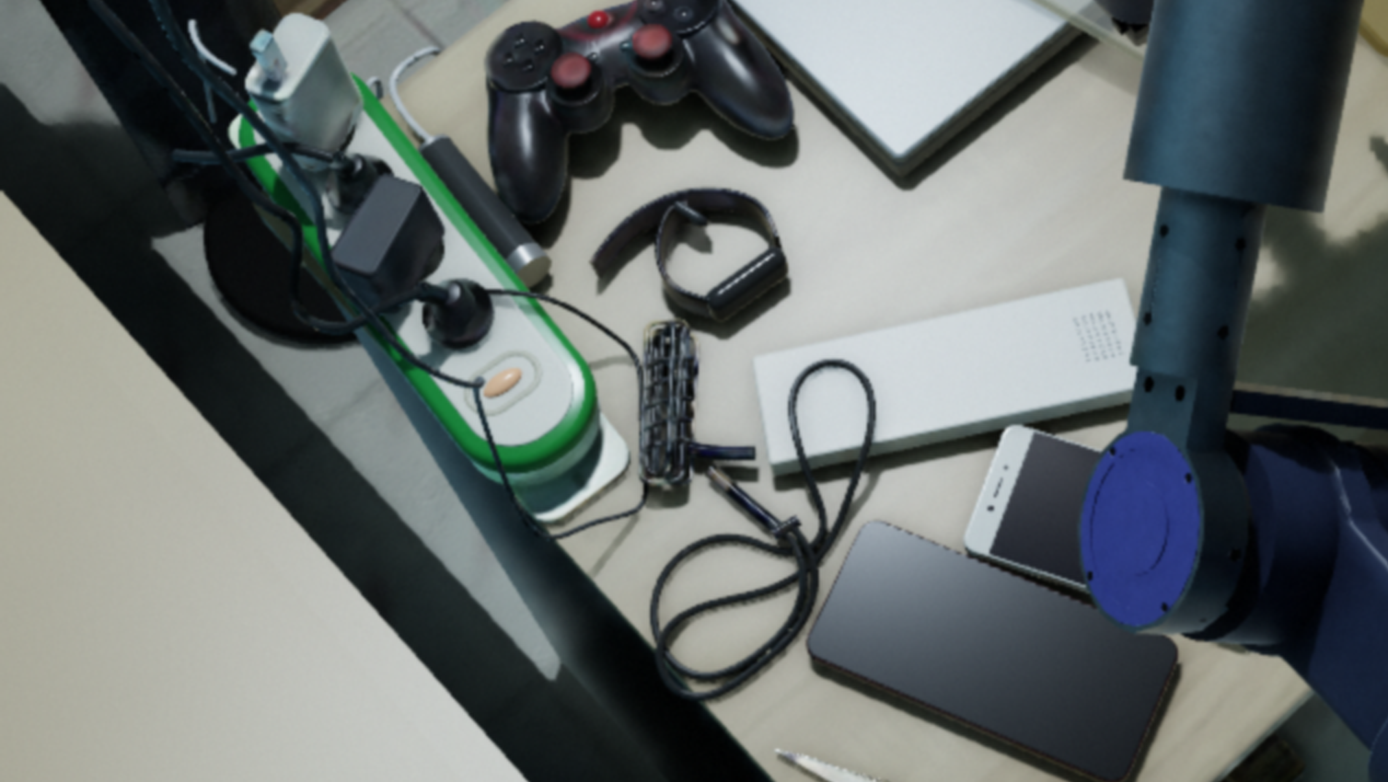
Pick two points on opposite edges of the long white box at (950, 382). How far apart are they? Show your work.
Actual size: about 6.1 cm
Edges: (937, 318), (962, 438)
Size in the image = sqrt((962 - 937)^2 + (438 - 318)^2) = 123 px
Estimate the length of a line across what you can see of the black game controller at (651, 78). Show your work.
Actual size: about 14.7 cm
Edges: (486, 137), (759, 41)
Size in the image = sqrt((759 - 486)^2 + (137 - 41)^2) = 289 px
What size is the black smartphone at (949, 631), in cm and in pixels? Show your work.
Actual size: about 16.0 cm
Edges: (834, 583), (1153, 718)
Size in the image = sqrt((1153 - 834)^2 + (718 - 583)^2) = 346 px
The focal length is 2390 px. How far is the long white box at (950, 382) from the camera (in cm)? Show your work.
Distance from the camera = focal length * actual size / size in the image = 2390 * 6.1 / 123 = 118.5 cm
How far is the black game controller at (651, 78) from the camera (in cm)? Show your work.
Distance from the camera = focal length * actual size / size in the image = 2390 * 14.7 / 289 = 121.6 cm
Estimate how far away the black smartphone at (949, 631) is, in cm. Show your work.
Distance from the camera = focal length * actual size / size in the image = 2390 * 16.0 / 346 = 110.5 cm
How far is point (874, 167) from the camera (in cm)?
121.9
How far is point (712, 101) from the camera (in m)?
1.216
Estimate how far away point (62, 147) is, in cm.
216.2
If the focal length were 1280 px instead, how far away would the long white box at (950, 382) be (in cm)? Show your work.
Distance from the camera = focal length * actual size / size in the image = 1280 * 6.1 / 123 = 63.5 cm
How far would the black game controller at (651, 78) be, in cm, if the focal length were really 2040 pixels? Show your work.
Distance from the camera = focal length * actual size / size in the image = 2040 * 14.7 / 289 = 103.8 cm
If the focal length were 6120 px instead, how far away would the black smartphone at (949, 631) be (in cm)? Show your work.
Distance from the camera = focal length * actual size / size in the image = 6120 * 16.0 / 346 = 283.0 cm
